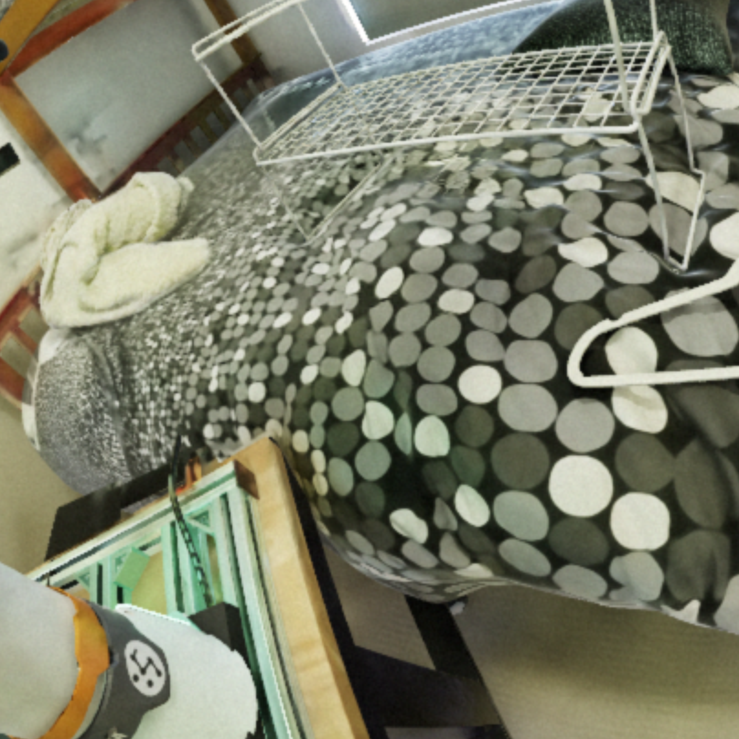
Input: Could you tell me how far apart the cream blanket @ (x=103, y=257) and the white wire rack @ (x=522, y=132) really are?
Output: 100.2 cm.
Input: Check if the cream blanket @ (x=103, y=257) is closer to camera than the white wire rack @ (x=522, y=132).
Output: No.
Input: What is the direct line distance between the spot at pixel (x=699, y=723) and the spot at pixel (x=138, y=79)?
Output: 244.9 cm.
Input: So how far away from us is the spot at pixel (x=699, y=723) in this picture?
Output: 69.2 cm.
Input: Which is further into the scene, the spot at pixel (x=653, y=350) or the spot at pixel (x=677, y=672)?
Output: The spot at pixel (x=677, y=672).
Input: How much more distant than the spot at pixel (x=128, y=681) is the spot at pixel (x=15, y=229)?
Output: 98.2 cm.
